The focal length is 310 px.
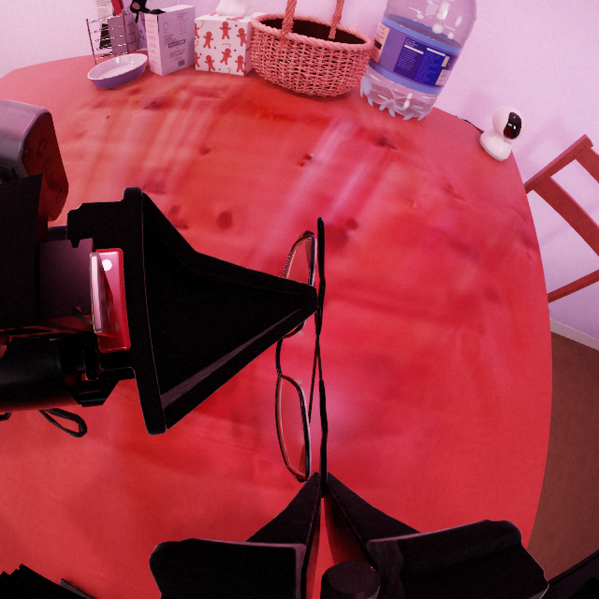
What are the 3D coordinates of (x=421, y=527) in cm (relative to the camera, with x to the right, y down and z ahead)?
(11.8, 22.1, 22.2)

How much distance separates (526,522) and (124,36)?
3.791ft

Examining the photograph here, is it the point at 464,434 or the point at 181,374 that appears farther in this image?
the point at 464,434

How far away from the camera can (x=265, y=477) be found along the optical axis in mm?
229

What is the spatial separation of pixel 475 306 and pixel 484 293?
30 millimetres

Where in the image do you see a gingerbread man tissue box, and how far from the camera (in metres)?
(224, 51), 0.449 metres

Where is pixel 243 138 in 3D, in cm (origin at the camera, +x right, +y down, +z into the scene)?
(-8.2, -23.6, 40.2)

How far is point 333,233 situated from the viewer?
1.143ft

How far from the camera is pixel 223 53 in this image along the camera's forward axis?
45.5cm

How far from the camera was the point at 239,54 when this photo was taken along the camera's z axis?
1.488 ft

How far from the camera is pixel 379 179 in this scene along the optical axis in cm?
40.7

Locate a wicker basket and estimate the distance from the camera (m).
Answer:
(278, 43), 0.395 m

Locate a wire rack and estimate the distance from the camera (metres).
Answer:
[122,32], 0.443 metres

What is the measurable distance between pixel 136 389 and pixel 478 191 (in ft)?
1.884

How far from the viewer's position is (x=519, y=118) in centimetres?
42.7

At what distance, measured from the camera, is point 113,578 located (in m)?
0.156

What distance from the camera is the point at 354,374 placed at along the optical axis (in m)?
0.281

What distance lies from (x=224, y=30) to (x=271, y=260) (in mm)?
489

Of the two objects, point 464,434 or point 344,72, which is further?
point 344,72

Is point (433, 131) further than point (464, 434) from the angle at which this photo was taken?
Yes

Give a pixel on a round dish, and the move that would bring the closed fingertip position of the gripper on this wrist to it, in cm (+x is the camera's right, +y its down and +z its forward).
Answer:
[115, 77], offset (-37.8, -52.3, 30.5)

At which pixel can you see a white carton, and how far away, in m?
(179,32), 0.413 m
